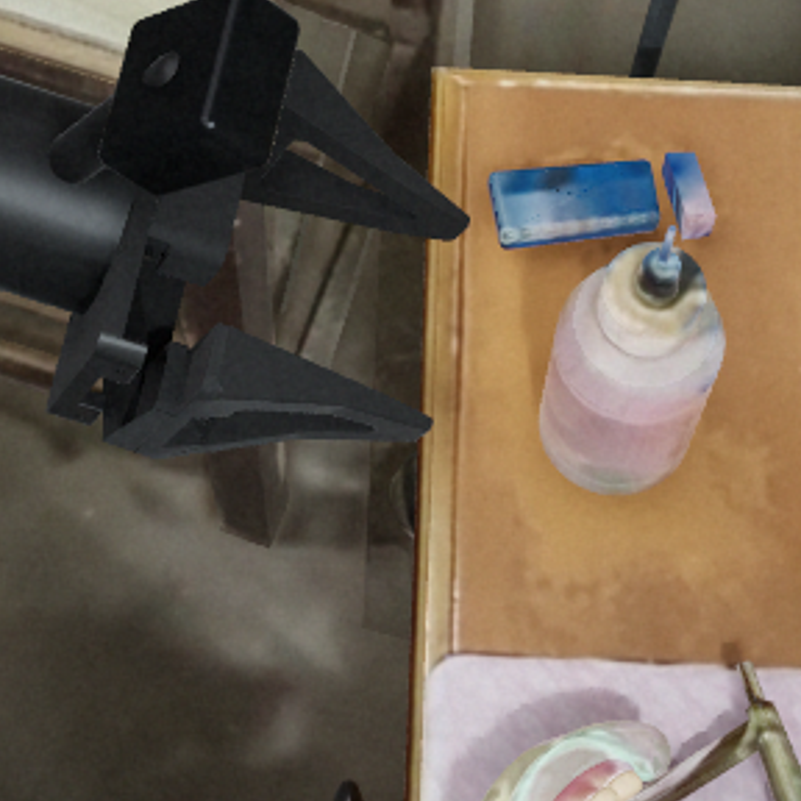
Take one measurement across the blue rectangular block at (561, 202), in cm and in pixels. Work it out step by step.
Physical span ≈ 5.2 cm
Opposite edges: (492, 211), (656, 191)
Span in pixels = sqrt((656 - 492)^2 + (211 - 191)^2) = 165 px
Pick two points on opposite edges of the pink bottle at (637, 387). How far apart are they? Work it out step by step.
Physical span ≈ 4.4 cm
Opposite edges: (548, 362), (703, 406)
Span in pixels = sqrt((703 - 548)^2 + (406 - 362)^2) = 161 px
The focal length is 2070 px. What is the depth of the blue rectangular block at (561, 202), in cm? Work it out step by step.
Depth = focal length * physical span / span in pixels = 2070 * 5.2 / 165 = 65.2 cm
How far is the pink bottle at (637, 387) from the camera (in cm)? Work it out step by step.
Depth = focal length * physical span / span in pixels = 2070 * 4.4 / 161 = 56.6 cm
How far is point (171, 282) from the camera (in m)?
0.595
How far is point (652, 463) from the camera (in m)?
0.598
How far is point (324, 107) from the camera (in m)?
0.578
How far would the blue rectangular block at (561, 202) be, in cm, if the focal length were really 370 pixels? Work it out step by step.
Depth = focal length * physical span / span in pixels = 370 * 5.2 / 165 = 11.7 cm
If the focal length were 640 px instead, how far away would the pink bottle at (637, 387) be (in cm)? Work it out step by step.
Depth = focal length * physical span / span in pixels = 640 * 4.4 / 161 = 17.5 cm
